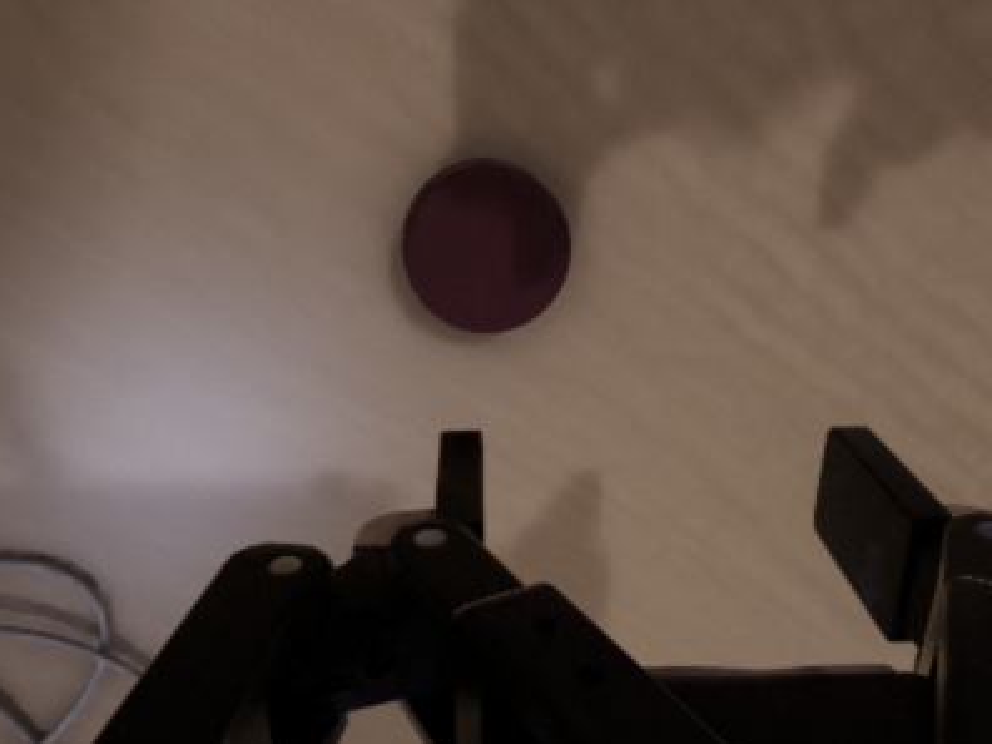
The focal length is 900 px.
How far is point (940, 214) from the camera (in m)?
0.235
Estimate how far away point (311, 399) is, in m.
0.235
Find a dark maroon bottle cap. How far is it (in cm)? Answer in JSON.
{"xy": [502, 221], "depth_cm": 21.0}
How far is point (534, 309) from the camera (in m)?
0.220
